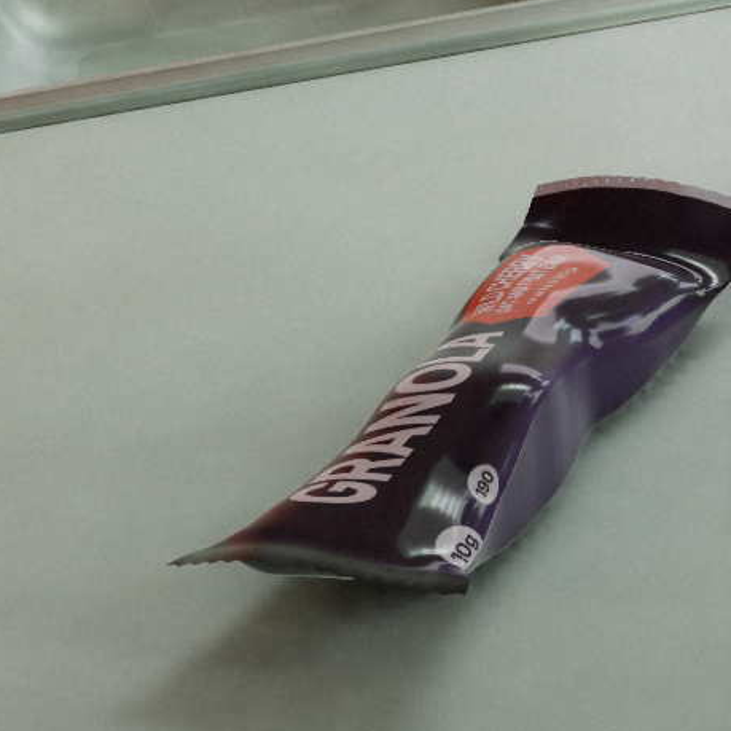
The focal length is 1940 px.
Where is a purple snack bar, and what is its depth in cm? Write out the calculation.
Location: (480, 462)
Endpoints: (426, 358), (559, 488)
Size in the image = √((559 − 426)² + (488 − 358)²) = 186 px
Physical size ≈ 3.3 cm
Depth = focal length × physical size / size in the image = 1940 × 3.3 / 186 = 34.4 cm
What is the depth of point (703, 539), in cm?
32.2
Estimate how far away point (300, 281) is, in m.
0.435
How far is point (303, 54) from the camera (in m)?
0.559
